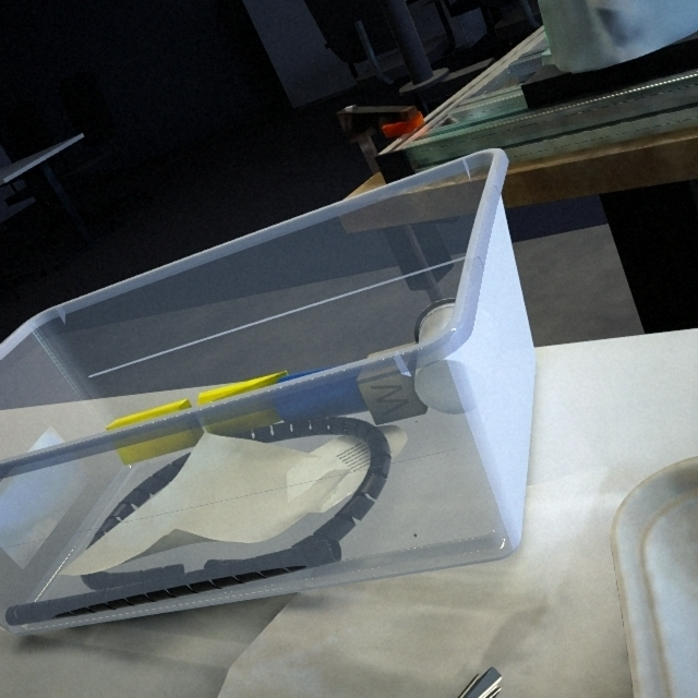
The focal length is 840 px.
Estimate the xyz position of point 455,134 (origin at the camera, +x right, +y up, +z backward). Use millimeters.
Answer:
(95, 192, -754)

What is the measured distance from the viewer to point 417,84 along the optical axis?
117.8 centimetres

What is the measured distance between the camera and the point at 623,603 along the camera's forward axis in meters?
0.240

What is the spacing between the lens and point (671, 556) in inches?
10.53

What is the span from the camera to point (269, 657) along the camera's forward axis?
0.337 meters

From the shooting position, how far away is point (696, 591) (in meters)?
0.267

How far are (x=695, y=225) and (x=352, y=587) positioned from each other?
0.466 meters

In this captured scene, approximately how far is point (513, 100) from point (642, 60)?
16.7 centimetres

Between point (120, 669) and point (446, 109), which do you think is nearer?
point (120, 669)

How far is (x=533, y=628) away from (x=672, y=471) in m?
0.077

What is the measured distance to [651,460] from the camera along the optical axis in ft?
1.164

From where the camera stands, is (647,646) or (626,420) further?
(626,420)

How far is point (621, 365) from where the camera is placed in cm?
42.4

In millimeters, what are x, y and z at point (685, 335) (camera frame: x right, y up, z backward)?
(169, 7, -422)

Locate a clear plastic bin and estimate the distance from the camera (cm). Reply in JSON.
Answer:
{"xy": [347, 274], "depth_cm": 47.7}

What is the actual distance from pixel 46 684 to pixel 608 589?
0.885ft

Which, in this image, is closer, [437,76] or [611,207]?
[611,207]

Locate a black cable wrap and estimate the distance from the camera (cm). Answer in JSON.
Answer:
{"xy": [195, 589], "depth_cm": 38.5}

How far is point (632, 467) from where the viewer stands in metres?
0.357

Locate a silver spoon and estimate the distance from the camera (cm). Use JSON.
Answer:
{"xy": [484, 684], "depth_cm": 29.2}
